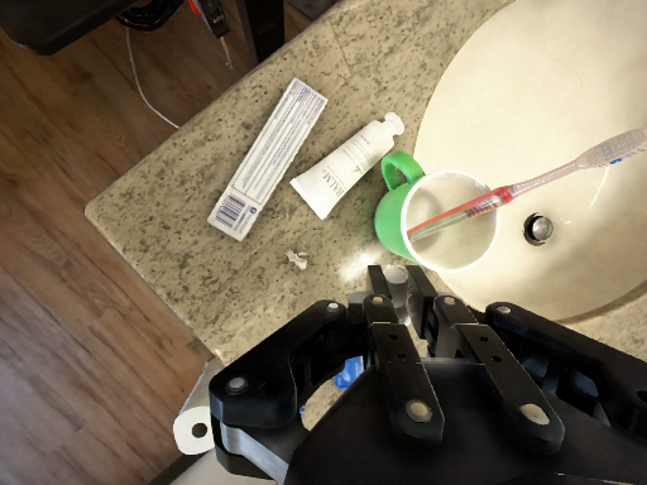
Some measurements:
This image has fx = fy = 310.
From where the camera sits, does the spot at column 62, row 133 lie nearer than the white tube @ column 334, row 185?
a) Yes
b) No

b) No

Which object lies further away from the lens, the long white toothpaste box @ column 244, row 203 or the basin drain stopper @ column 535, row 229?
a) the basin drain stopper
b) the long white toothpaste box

a) the basin drain stopper

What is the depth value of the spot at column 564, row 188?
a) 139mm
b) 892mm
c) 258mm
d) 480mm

d) 480mm

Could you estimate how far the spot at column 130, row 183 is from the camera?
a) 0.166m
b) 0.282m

b) 0.282m

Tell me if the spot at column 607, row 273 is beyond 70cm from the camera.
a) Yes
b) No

b) No

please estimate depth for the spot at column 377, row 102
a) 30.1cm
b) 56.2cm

a) 30.1cm

